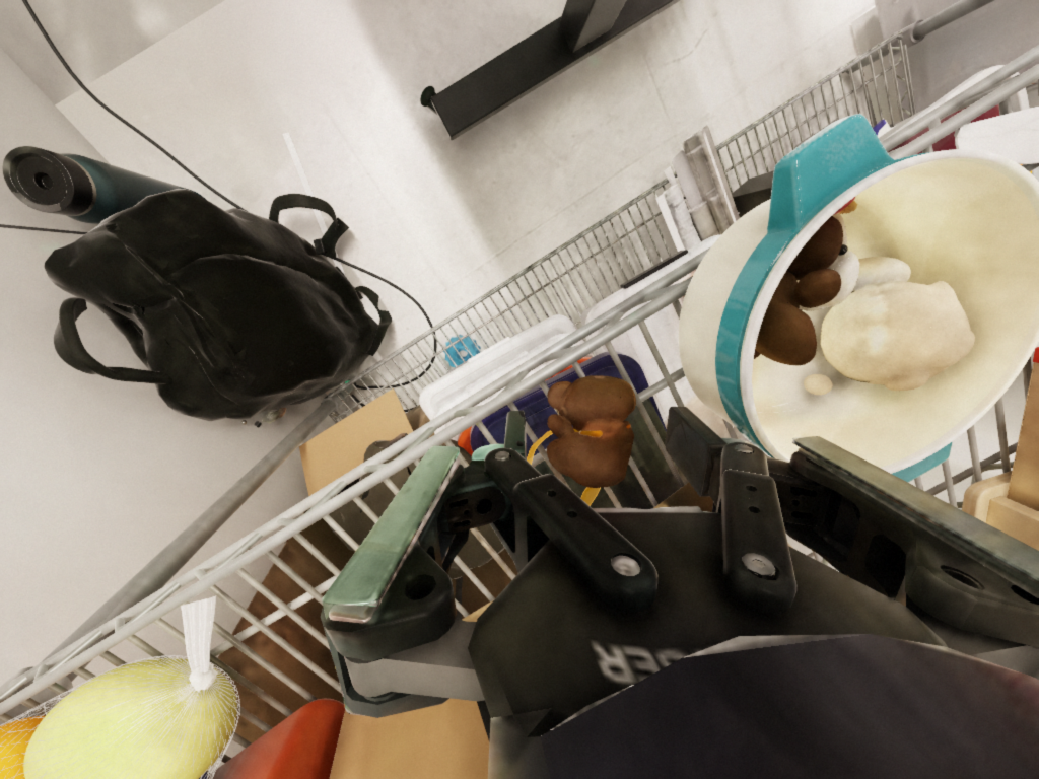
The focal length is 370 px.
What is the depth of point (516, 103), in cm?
77.0
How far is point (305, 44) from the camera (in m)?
0.701
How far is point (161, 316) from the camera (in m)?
0.467
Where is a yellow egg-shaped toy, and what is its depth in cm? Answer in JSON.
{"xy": [116, 723], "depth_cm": 17.9}
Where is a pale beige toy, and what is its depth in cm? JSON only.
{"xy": [883, 323], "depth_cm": 16.7}
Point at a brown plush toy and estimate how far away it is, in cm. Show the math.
Position in the image: (591, 446)
Opposite edges: (572, 478), (604, 376)
Apparent size = sqrt((604 - 572)^2 + (478 - 376)^2) = 107 px
Actual size ≈ 5.2 cm
Distance from the camera = focal length * actual size / apparent size = 370 * 5.2 / 107 = 18.0 cm
